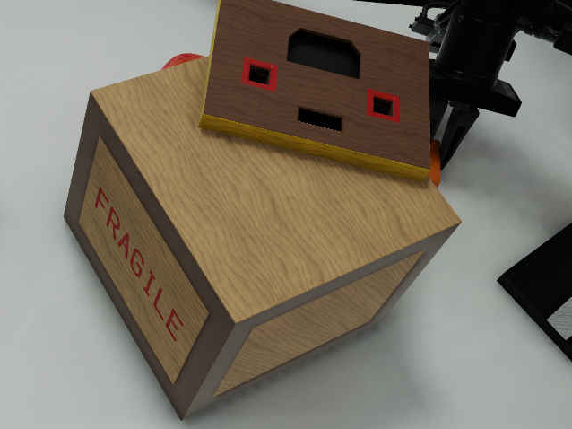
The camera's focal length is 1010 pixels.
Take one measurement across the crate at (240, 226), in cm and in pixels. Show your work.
True size ≈ 25.5 cm
Edges: (174, 66), (335, 345)
Apparent size = √((335 − 174)² + (345 − 66)²) = 322 px
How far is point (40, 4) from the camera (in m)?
0.97
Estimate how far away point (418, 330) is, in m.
0.87
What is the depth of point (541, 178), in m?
1.01
